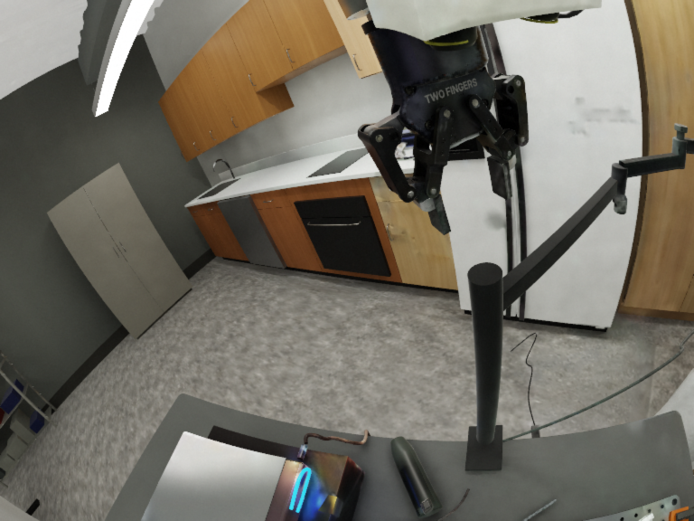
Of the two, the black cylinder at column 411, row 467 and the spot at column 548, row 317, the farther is the spot at column 548, row 317.
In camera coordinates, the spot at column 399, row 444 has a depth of 43.0 centimeters.
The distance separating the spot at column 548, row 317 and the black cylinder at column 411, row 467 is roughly 126.9 centimeters.
